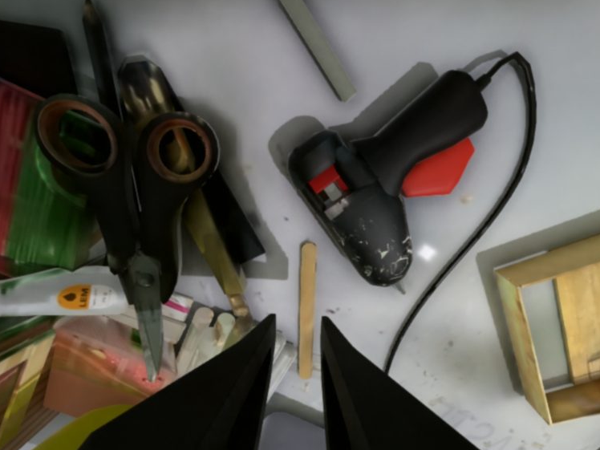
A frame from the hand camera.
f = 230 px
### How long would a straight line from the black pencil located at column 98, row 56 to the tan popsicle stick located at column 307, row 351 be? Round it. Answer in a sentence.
That's roughly 19 centimetres.

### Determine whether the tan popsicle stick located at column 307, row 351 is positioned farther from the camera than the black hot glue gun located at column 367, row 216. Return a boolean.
True

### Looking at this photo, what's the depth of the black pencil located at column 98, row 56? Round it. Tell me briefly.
Looks like 10 centimetres.

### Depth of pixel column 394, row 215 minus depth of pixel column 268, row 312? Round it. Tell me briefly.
Close to -4 centimetres.

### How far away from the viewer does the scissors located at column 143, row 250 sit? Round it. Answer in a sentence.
It's 11 centimetres away.

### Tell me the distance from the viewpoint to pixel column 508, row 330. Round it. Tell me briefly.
About 14 centimetres from the camera.

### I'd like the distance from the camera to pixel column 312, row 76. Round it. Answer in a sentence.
It's roughly 11 centimetres from the lens.

